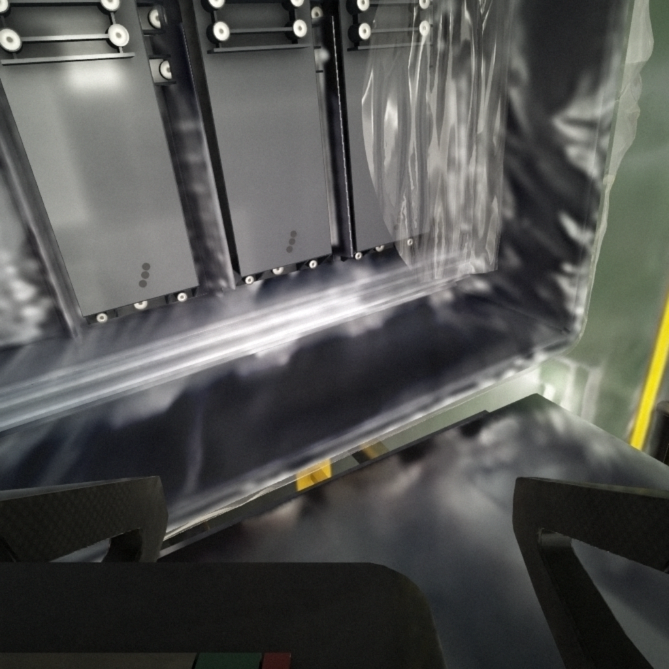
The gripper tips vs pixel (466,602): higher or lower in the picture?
Higher.

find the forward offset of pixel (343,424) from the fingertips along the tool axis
20.7 centimetres.

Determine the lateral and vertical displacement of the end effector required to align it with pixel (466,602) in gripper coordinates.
Right by 6.7 centimetres, down by 11.9 centimetres.

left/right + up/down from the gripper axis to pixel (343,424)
Right by 0.5 centimetres, down by 5.1 centimetres.

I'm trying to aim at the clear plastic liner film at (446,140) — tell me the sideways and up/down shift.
Right by 8.6 centimetres, up by 14.7 centimetres.

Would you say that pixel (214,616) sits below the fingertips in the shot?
Yes.

